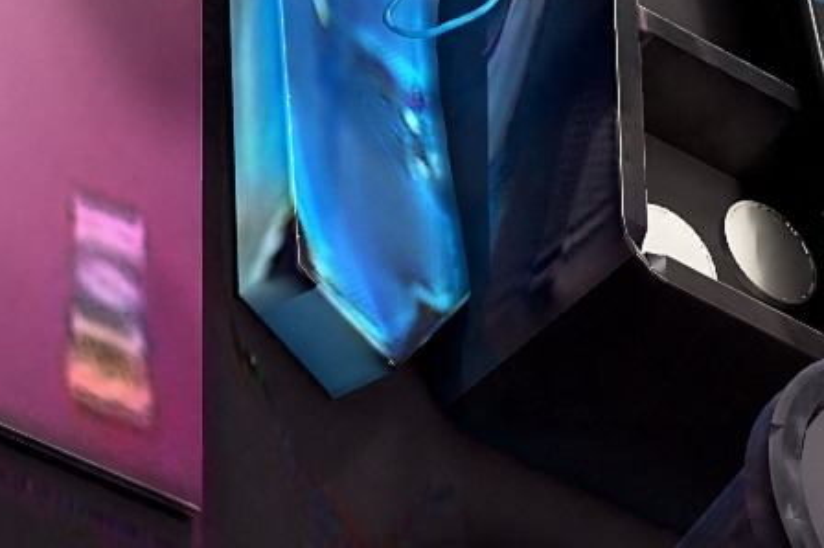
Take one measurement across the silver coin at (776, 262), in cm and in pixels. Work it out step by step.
Actual size ≈ 2.4 cm
Edges: (724, 211), (811, 297)
Apparent size = √((811 − 724)² + (297 − 211)²) = 122 px
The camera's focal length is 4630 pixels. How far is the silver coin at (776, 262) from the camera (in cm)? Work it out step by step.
Depth = focal length × actual size / apparent size = 4630 × 2.4 / 122 = 91.1 cm
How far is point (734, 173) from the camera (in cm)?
93.6
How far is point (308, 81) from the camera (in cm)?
92.0
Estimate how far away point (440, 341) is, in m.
0.909
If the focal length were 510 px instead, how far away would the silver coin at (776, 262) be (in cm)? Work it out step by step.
Depth = focal length × actual size / apparent size = 510 × 2.4 / 122 = 10.0 cm
